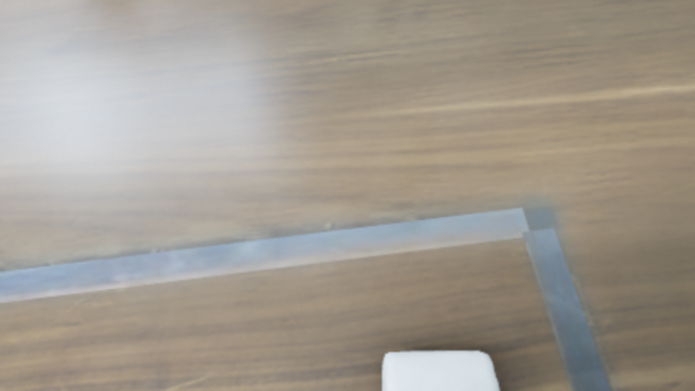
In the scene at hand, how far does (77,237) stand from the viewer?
310 mm

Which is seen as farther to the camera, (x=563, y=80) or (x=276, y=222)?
(x=563, y=80)

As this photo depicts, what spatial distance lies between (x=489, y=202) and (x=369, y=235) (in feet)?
0.235

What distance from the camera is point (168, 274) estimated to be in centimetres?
29.7

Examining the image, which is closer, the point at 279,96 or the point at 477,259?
the point at 477,259

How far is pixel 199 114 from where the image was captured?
0.351 metres

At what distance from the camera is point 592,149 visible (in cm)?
33.1

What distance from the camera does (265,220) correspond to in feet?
1.024

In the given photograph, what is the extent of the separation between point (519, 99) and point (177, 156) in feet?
0.712

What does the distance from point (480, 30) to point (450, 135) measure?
94 mm

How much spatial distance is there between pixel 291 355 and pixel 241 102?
167 mm

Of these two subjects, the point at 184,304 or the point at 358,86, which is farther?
the point at 358,86

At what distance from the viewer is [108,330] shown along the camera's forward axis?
0.928 feet

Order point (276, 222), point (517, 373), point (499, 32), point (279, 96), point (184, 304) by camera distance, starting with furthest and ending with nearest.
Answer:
point (499, 32)
point (279, 96)
point (276, 222)
point (184, 304)
point (517, 373)

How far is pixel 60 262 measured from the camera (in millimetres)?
302

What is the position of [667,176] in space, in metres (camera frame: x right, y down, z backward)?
(0.186, -0.011, -0.321)

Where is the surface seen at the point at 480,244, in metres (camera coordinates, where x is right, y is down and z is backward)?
(0.073, 0.027, -0.302)

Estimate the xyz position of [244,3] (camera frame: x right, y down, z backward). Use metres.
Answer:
(-0.075, -0.140, -0.401)

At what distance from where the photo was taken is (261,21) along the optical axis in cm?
39.2

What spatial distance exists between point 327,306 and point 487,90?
6.90 inches

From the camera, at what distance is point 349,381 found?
26.8 centimetres

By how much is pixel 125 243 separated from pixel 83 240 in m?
0.024

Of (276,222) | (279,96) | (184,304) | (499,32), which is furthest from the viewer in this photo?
(499,32)
